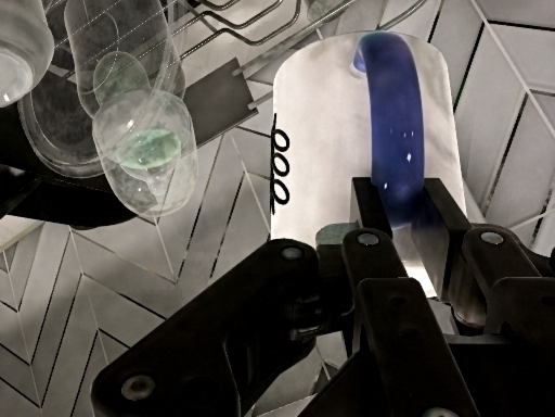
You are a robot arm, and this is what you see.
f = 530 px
Of the pair the point at x=414, y=280 and the point at x=553, y=61, the one farther out is the point at x=553, y=61.
The distance from the camera to the point at x=346, y=409 is eight centimetres.
From the viewpoint of this photo, the point at x=400, y=1 is fifty-five centimetres away.
Measured from the camera, the point at x=476, y=261 is twelve centimetres away.
The scene depth at the point at x=400, y=304 is nine centimetres.
Measured from the camera, the point at x=360, y=181 is sixteen centimetres away.
A string stretched from the point at x=346, y=409 to the point at x=553, y=61 would measure forty-nine centimetres.
The real-world distance between the point at x=476, y=261 and the point at x=360, y=181 is approximately five centimetres.
